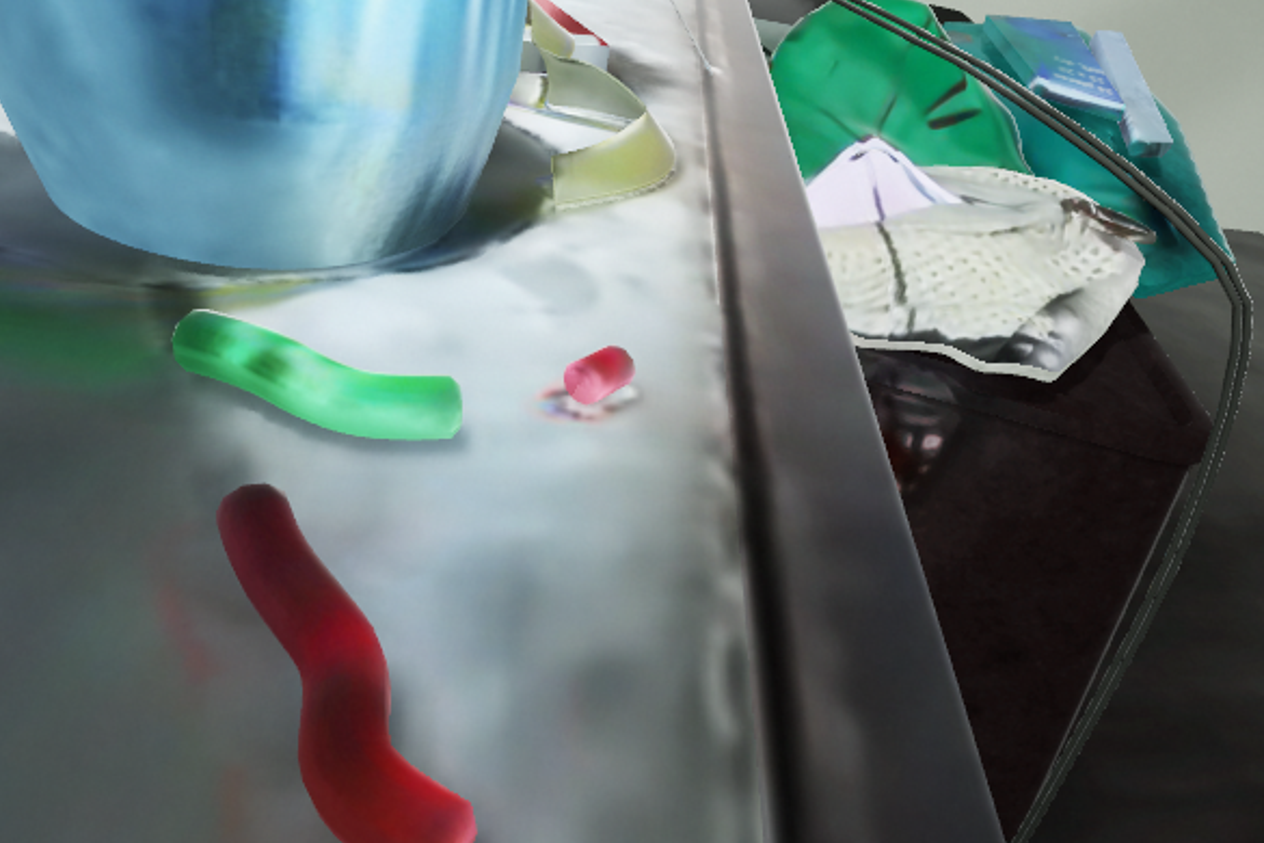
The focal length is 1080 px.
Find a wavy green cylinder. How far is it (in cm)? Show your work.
Position in the image: (405, 400)
Endpoints: (173, 343), (462, 421)
Size in the image = sqrt((462 - 173)**2 + (421 - 343)**2) = 299 px
Actual size ~ 3.1 cm
Distance = focal length * actual size / size in the image = 1080 * 3.1 / 299 = 11.2 cm
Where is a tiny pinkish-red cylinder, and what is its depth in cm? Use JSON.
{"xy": [599, 370], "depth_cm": 12.5}
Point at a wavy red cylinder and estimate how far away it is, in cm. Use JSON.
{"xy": [340, 777], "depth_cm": 7.2}
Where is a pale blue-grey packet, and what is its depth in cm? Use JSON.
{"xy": [1152, 130], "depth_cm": 78.0}
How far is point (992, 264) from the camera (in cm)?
71.6
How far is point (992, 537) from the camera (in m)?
0.799
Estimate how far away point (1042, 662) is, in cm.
83.4
